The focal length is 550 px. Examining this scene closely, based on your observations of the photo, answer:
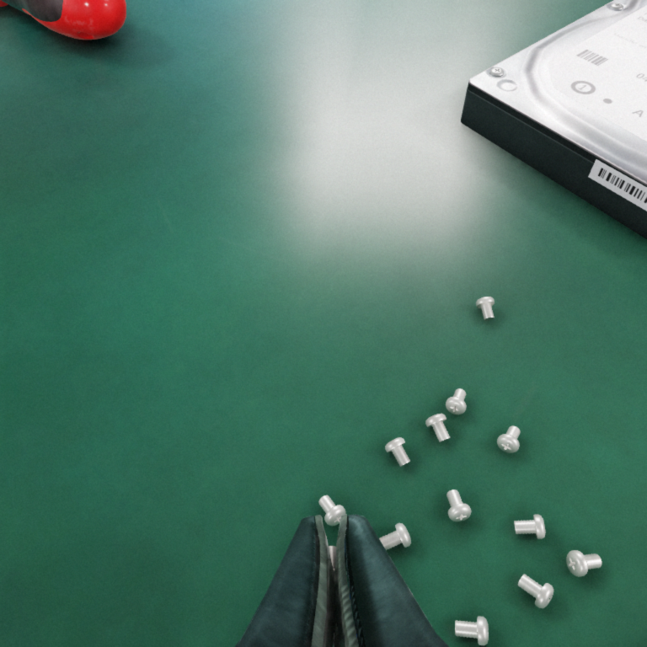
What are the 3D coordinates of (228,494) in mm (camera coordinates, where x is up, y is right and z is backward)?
(-43, -24, -138)

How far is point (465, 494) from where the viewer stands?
13.6cm

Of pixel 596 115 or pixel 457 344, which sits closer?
pixel 457 344

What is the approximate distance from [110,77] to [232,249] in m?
0.130

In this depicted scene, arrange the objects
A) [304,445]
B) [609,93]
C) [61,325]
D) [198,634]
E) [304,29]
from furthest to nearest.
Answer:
[304,29], [609,93], [61,325], [304,445], [198,634]

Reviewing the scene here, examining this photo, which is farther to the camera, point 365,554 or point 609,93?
point 609,93

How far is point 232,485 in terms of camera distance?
14.0 centimetres

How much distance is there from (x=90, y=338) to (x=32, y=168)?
0.308 feet

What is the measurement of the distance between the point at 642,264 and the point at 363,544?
0.144m

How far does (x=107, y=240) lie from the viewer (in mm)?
193

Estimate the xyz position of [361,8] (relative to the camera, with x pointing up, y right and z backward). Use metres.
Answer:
(0.161, 0.020, -0.284)

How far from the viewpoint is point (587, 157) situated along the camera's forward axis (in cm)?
18.4

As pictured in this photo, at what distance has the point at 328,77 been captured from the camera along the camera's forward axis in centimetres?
24.8

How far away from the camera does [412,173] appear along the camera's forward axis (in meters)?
0.207

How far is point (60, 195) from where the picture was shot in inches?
8.22

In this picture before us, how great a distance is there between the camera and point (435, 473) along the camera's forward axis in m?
0.139

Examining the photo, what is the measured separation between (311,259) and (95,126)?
0.399ft

